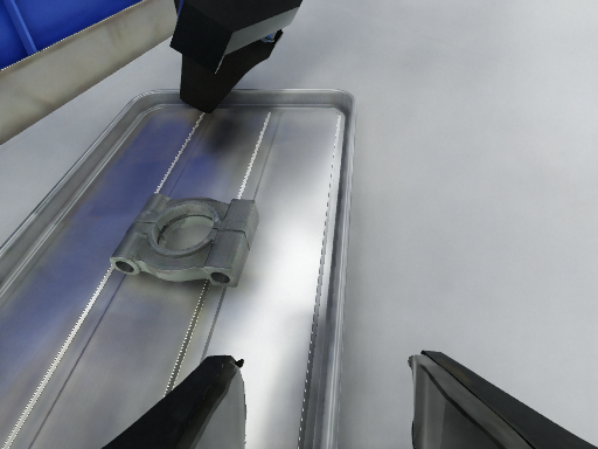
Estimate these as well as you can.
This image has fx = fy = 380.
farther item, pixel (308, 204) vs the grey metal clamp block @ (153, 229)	Pixel (308, 204).
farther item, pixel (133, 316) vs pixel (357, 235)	Pixel (357, 235).
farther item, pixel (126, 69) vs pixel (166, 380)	Pixel (126, 69).
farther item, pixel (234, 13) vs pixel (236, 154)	Pixel (236, 154).
